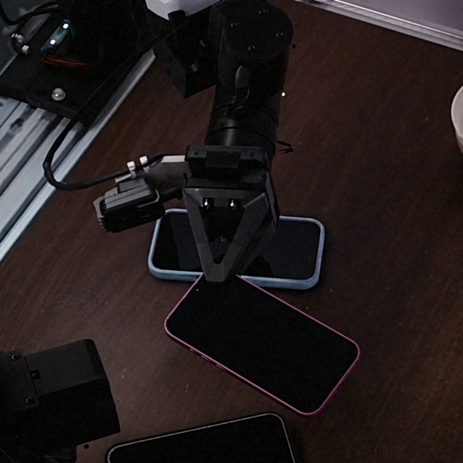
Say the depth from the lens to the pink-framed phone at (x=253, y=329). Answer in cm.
136

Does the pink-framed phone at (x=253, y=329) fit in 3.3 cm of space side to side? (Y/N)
N.

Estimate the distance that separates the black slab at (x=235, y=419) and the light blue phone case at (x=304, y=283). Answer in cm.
15

